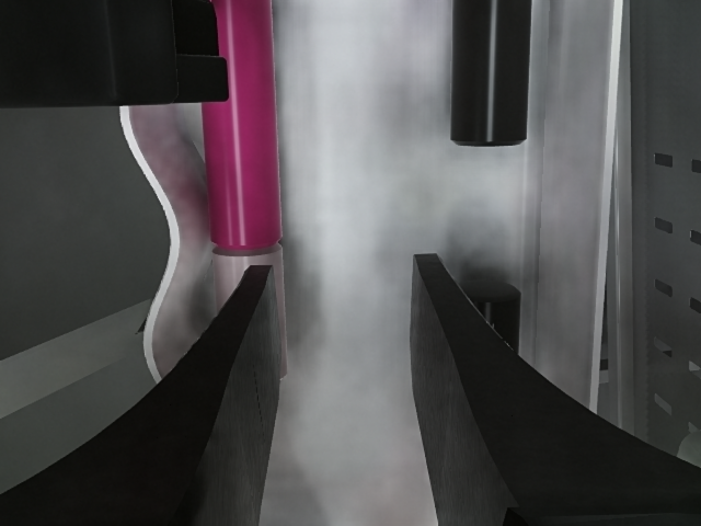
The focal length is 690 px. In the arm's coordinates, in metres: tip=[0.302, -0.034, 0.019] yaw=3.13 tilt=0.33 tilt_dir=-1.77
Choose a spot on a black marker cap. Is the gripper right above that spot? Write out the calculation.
Black marker cap: at (477, 87)
Going straight down, the gripper lands at: (334, 264)
Error right in the picture ≈ 0.029 m
Error up in the picture ≈ 0.038 m
Picture right, in the arm's axes = (cos(yaw), sin(yaw)) = (cos(3.13), sin(3.13)) = (-1.000, 0.012)
Picture up, in the arm's axes = (-sin(yaw), cos(yaw)) = (-0.012, -1.000)
Move = error right × picture right + error up × picture up = 0.029 × (-1.000, 0.012) + 0.038 × (-0.012, -1.000) = (-0.029, -0.038) m
New position = tip + move = (0.302, -0.034) + (-0.029, -0.038) = (0.273, -0.072) m
Distance to move = √((-0.029)² + (-0.038)²) = 0.048 m
Lined up (within 0.02 m)? 0.048 ≥ 0.02, so no
